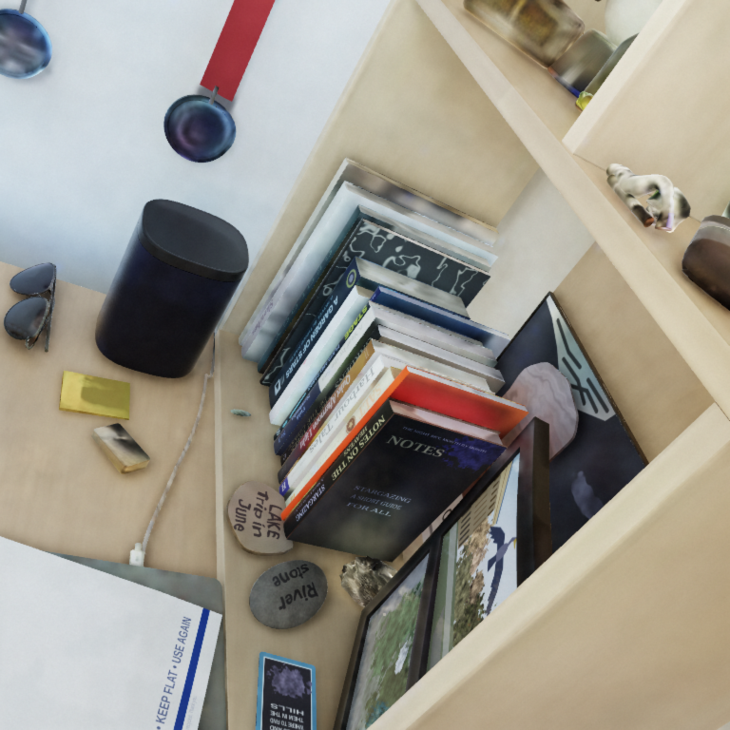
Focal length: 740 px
In this image, which is closer: the orange book @ (484, 405) or the sunglasses @ (22, 314)?

orange book

please estimate depth for the dark patterned book @ (461, 282)
I need it in inches. Just the number.

33.2

Say whether the blue book @ (424, 312) sits closer to the lens than the grey laptop @ (176, 585) does. Return a boolean.

false

